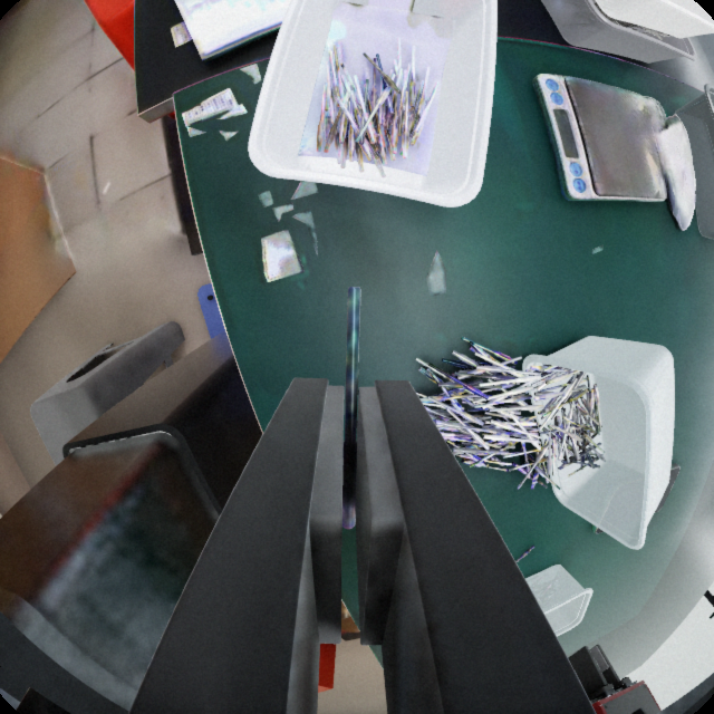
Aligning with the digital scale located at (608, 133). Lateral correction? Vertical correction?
206 mm to the right, 159 mm up.

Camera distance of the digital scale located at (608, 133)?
Approximately 174 mm.

